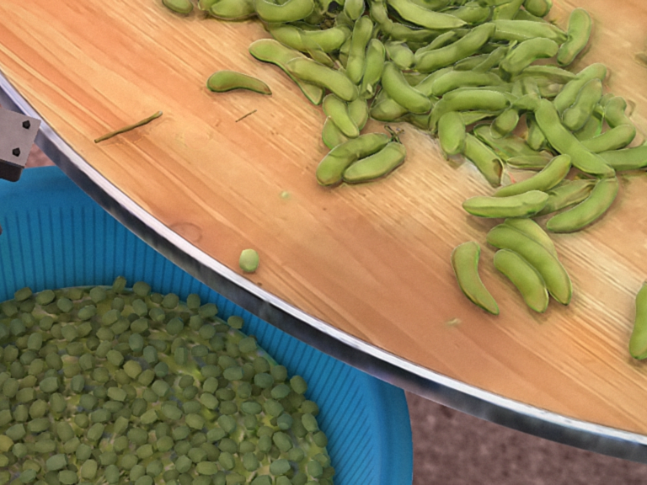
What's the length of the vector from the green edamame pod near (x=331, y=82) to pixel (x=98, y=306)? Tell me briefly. The distance is about 322 mm.
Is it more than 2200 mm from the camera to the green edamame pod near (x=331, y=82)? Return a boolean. false
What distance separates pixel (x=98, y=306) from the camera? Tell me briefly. 1278 mm from the camera.
